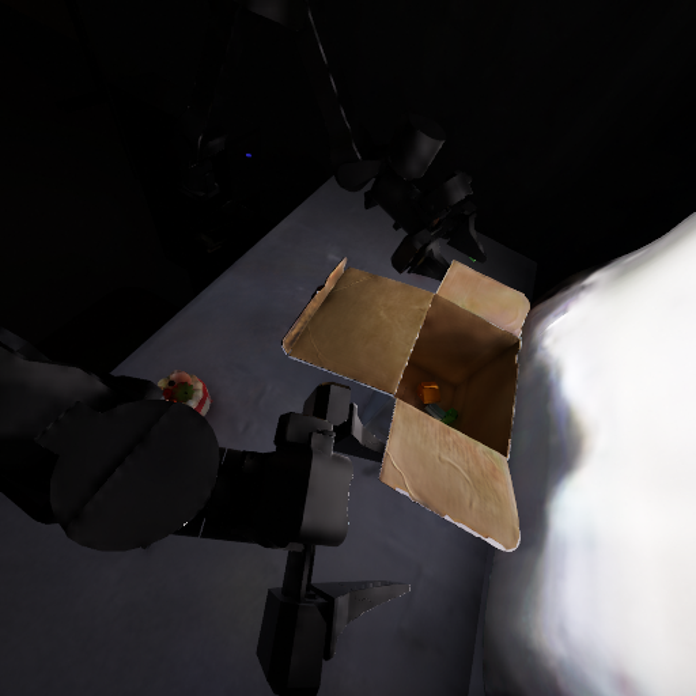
measured depth of the cardboard box at (388, 322) - 0.38 m
point (348, 161) depth value - 0.45 m
which farther point (437, 148) or point (310, 533) - point (437, 148)
point (61, 499)/point (458, 356) farther from lens - point (458, 356)
point (292, 26) depth - 0.37 m
sensor-to-point (303, 552) distance - 0.20 m
